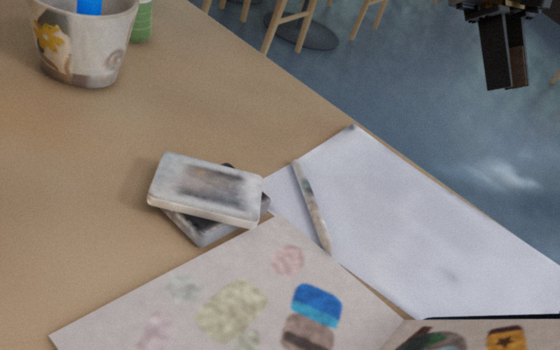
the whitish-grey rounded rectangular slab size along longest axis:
0.093 meters
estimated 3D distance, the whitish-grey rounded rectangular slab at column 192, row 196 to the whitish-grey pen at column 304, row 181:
0.133 meters
